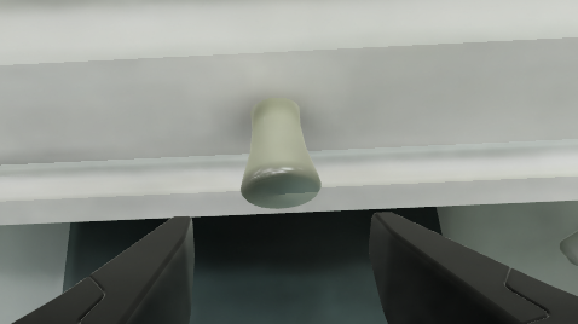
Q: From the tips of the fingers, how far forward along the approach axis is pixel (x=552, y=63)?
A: 2.0 cm.
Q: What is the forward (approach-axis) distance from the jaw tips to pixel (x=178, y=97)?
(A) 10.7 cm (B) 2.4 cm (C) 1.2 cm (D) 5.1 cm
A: B
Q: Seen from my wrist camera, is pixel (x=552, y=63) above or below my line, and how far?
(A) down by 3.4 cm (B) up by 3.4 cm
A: B
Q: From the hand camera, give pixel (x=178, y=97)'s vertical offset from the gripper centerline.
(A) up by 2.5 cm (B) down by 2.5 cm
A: A
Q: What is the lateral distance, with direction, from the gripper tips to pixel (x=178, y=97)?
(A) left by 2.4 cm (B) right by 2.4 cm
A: A
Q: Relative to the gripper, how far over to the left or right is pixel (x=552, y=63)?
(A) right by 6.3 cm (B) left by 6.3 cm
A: A
